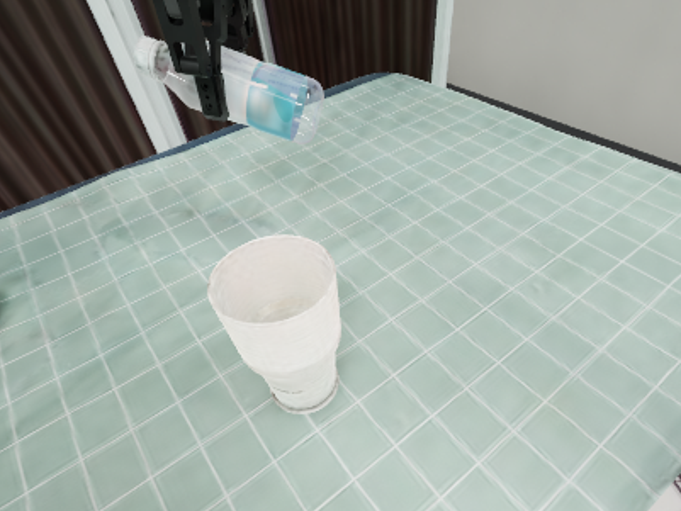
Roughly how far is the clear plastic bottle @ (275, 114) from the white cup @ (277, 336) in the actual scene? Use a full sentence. A straight line from the clear plastic bottle @ (275, 114) to the white cup @ (277, 336) would be 21.8 cm long.
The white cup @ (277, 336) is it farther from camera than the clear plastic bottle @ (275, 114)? no
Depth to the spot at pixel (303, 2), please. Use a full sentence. The distance from the camera to the spot at pixel (303, 2) is 92.9 cm.
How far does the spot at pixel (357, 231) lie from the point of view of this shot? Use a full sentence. From the viewpoint of this photo, the spot at pixel (357, 231) is 48.3 cm away.
